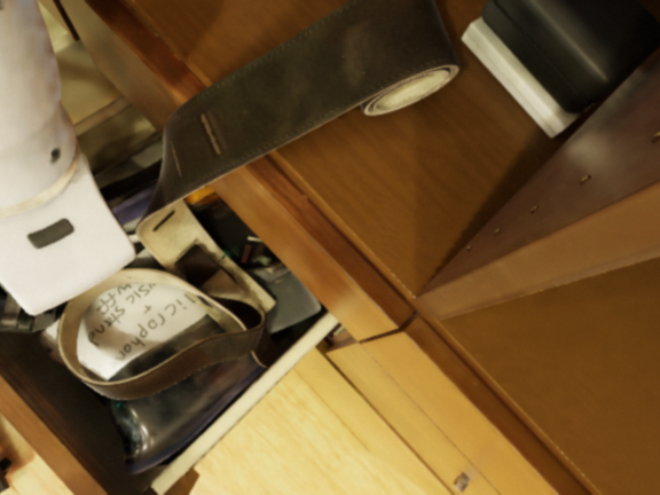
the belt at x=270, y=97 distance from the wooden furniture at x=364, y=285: 13 cm
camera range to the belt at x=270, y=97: 26 cm
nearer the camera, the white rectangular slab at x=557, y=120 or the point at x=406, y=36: the point at x=406, y=36
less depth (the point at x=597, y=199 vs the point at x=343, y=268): the point at x=597, y=199
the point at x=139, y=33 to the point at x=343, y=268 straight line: 20 cm
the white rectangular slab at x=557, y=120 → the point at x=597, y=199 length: 20 cm
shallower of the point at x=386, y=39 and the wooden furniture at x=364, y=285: the point at x=386, y=39
